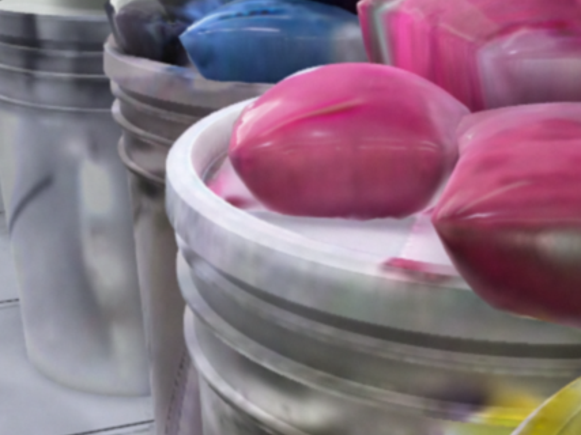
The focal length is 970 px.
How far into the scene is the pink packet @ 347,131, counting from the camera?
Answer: 14.7 inches
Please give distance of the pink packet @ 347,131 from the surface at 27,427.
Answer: 25.1 inches
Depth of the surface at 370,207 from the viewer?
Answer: 15.2 inches
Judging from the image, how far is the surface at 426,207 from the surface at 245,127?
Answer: 3.1 inches
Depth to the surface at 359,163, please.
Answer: 14.7 inches
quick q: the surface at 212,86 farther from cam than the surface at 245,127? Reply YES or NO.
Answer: YES
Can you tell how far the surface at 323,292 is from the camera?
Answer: 13.2 inches
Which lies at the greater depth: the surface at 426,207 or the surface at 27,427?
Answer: the surface at 27,427
